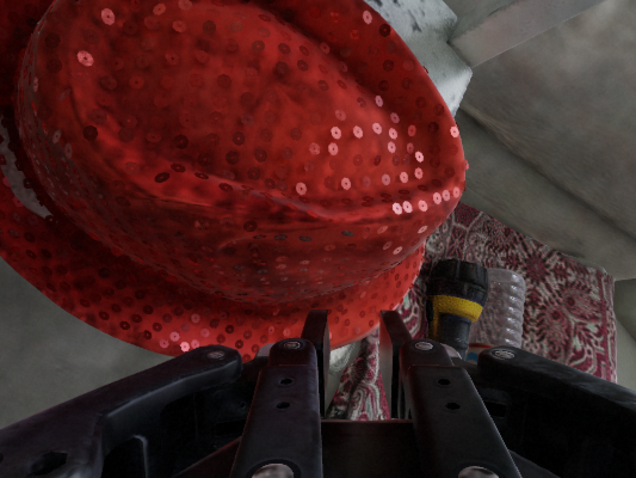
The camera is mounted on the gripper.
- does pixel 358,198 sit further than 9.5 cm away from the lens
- Yes
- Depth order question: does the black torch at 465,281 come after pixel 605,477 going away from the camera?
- Yes
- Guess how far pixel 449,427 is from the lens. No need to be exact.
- 0.06 m
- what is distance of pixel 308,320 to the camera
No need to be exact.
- 0.14 m
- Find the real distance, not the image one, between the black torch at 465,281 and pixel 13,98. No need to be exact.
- 0.41 m
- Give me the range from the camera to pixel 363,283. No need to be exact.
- 0.25 m
